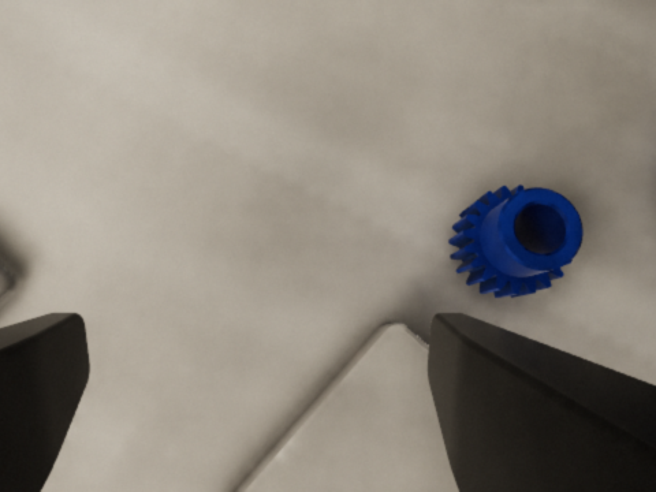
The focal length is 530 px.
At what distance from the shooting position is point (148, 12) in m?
0.125

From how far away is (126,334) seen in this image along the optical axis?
0.366 feet

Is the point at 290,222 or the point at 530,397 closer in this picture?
the point at 530,397

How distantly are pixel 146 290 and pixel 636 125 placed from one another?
0.117m

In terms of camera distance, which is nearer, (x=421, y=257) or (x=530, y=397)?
(x=530, y=397)

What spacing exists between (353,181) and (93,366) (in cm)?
6.9

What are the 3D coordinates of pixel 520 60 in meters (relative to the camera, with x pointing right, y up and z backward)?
(0.045, 0.044, -0.127)

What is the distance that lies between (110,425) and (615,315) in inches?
4.33

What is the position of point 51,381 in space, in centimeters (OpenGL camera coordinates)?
(-3.4, -1.7, -6.4)

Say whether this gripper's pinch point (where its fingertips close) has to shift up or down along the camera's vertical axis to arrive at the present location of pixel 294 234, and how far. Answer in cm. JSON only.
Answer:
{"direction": "up", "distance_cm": 1.8}

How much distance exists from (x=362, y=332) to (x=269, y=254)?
26 mm

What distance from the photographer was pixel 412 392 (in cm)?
9.9

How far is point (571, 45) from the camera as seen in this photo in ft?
0.423

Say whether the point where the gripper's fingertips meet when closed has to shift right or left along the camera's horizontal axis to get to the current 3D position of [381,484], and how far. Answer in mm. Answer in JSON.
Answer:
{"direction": "right", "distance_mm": 20}

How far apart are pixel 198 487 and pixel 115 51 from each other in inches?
3.91

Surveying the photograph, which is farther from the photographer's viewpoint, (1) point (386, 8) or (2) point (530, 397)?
(1) point (386, 8)

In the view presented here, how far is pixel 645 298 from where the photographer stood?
0.391ft

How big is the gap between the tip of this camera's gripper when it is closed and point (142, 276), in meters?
0.048

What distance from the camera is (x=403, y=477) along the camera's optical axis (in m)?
0.097

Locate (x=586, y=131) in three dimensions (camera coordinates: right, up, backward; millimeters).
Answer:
(59, 26, -125)

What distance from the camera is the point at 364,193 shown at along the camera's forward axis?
0.120m

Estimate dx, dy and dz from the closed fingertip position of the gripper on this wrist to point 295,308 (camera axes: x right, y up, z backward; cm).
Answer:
(0.3, 0.2, -3.7)

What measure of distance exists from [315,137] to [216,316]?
0.151 feet

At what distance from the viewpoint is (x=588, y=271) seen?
11.9cm

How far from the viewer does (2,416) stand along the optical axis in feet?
0.180
